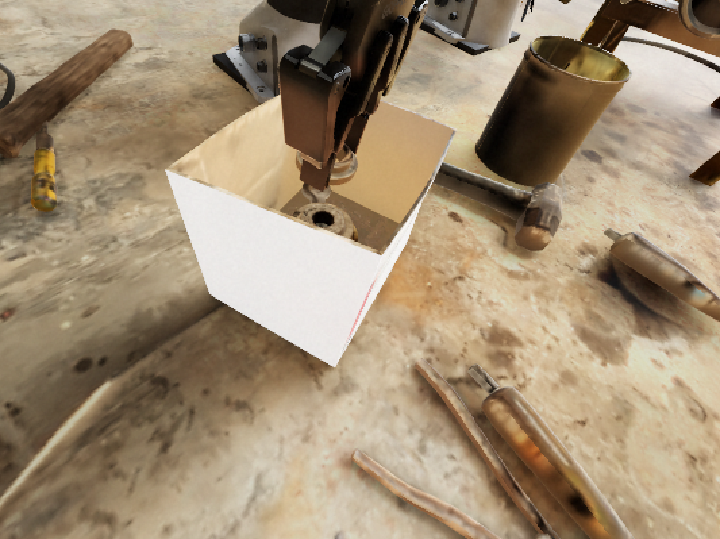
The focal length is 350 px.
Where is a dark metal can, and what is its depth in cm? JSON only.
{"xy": [530, 143], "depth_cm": 42.1}
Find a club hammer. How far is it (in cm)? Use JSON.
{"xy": [509, 201], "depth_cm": 39.5}
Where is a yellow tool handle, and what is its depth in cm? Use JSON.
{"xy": [46, 156], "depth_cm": 38.0}
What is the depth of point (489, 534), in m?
0.225
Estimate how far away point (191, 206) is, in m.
0.222
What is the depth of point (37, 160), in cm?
37.3
